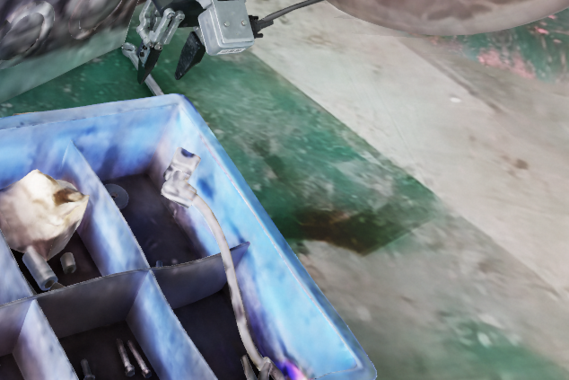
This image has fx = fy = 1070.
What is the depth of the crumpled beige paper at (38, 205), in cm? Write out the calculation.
True span: about 6.7 cm
Opposite edges: (20, 251), (50, 176)
Span in the image = sqrt((50 - 20)^2 + (251 - 176)^2) = 81 px
Distance from the camera = focal length * true span / span in the image = 1070 * 6.7 / 81 = 88.5 cm
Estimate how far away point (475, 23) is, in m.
1.245
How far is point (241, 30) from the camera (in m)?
0.997
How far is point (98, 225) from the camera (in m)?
0.907
